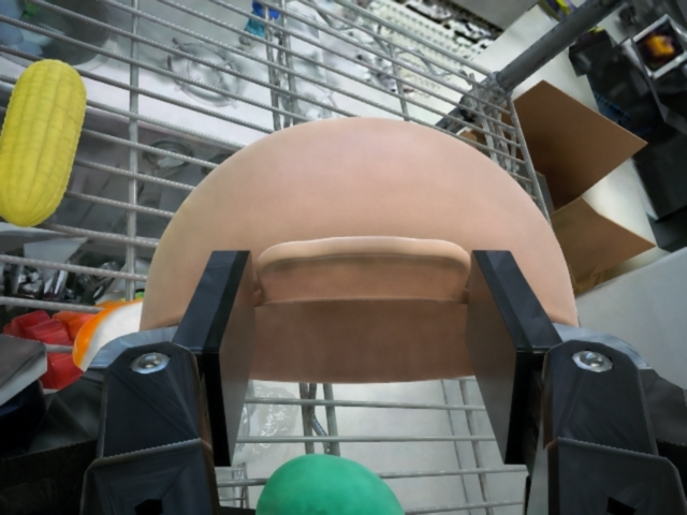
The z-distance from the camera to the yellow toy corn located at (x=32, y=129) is 285 mm.
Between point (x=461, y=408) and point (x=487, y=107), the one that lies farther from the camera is point (x=487, y=107).
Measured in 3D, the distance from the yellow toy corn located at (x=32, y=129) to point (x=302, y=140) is 190 mm.
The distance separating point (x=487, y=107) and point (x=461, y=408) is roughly 344 mm.
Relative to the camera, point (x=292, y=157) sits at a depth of 144 mm.
